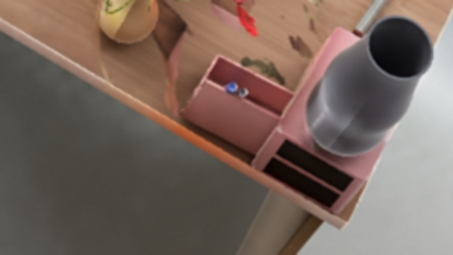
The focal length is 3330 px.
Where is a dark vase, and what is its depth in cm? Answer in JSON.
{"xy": [359, 111], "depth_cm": 352.9}
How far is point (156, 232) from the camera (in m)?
4.498
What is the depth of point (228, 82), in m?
3.774
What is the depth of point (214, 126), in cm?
373.5
